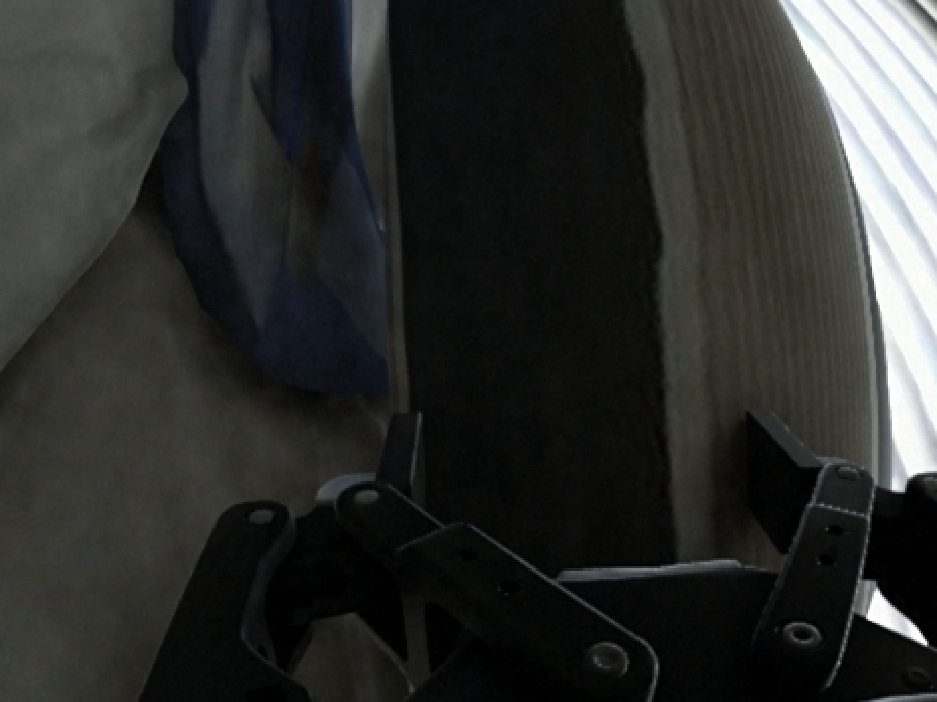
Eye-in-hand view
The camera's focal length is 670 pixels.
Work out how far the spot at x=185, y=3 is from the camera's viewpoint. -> ~14.4 cm
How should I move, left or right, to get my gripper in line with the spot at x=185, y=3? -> left
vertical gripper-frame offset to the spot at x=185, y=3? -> up: 11.4 cm
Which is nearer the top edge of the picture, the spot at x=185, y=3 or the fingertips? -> the spot at x=185, y=3
